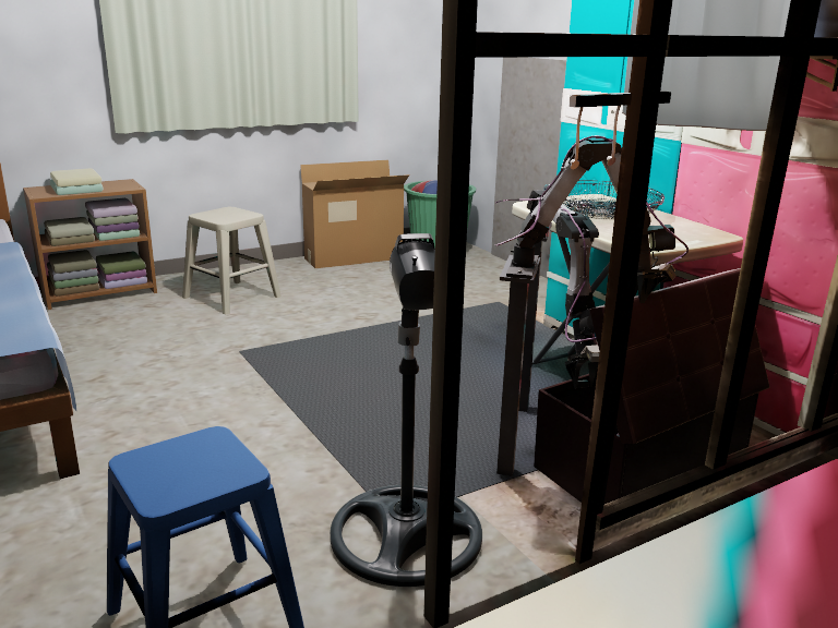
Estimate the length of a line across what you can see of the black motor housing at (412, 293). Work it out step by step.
True size ≈ 29.1 cm
Endpoints: (412, 233), (412, 345)
Size in the image = 345 - 233 = 112 px
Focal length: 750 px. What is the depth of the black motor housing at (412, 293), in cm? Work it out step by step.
Distance = focal length * true size / size in the image = 750 * 29.1 / 112 = 194.9 cm
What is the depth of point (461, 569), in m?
2.024
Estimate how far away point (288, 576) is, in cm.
173.8
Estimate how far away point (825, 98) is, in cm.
234.8
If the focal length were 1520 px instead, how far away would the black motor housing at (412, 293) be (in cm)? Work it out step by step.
Distance = focal length * true size / size in the image = 1520 * 29.1 / 112 = 394.9 cm
